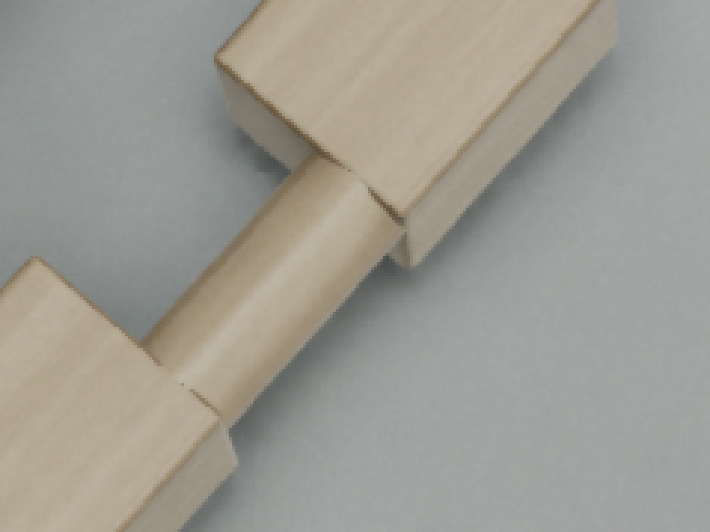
### Q: distance between point column 696, row 286 and point column 57, row 378?
[1] 0.062 meters [2] 0.034 meters
1

### Q: distance between point column 417, row 518 and point column 352, row 518?
0.005 meters.

### Q: distance between point column 574, row 218 and point column 295, row 194?
[1] 0.024 meters [2] 0.041 meters
2

### How far back from the lens is point column 417, row 518?
[1] 0.741 meters [2] 0.503 meters
2

### In this image, is point column 696, row 286 over 0.2 meters away from the camera?
[1] No [2] Yes
2

### Estimate the distance from the camera to point column 57, row 378.
[1] 1.017 meters [2] 0.470 meters
2

### i need the depth for point column 574, row 218
[1] 0.968 meters [2] 0.508 meters
2

### Depth estimate for point column 295, row 194, please.
[1] 0.776 meters [2] 0.473 meters
2

